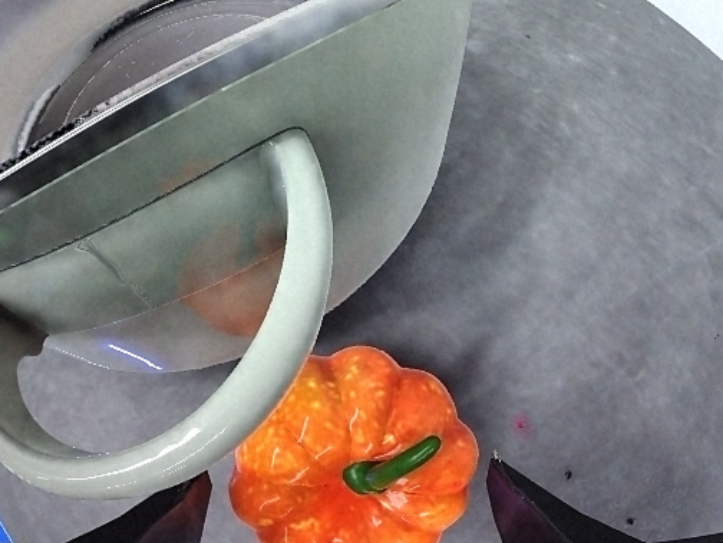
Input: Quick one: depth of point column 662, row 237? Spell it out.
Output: eighteen centimetres
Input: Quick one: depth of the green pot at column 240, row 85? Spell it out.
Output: four centimetres
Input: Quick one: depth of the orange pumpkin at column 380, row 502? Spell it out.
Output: ten centimetres
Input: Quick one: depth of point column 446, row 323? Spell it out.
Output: sixteen centimetres
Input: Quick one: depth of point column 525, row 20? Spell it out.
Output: twenty-five centimetres
